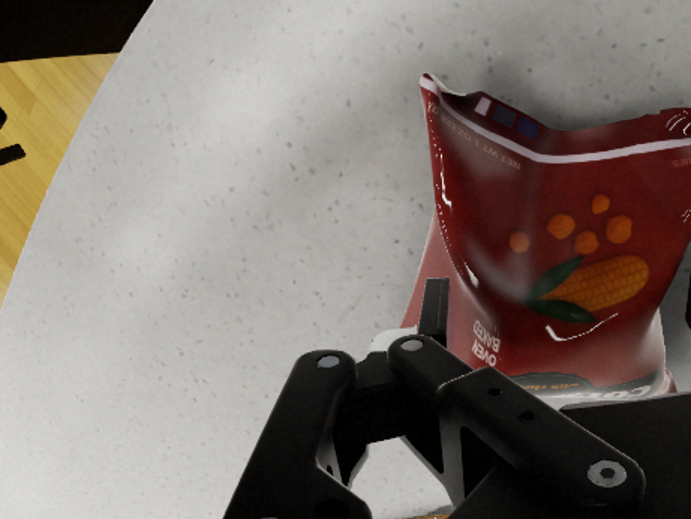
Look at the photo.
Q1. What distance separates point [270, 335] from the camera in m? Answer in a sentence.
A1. It's 0.259 m away.

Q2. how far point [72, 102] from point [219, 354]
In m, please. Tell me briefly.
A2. About 1.201 m.

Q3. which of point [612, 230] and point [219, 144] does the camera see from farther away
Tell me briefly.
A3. point [219, 144]

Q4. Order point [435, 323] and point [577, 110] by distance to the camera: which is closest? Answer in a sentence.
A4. Point [435, 323] is closest.

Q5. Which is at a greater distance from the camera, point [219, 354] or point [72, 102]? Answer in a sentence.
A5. Point [72, 102], it's more distant.

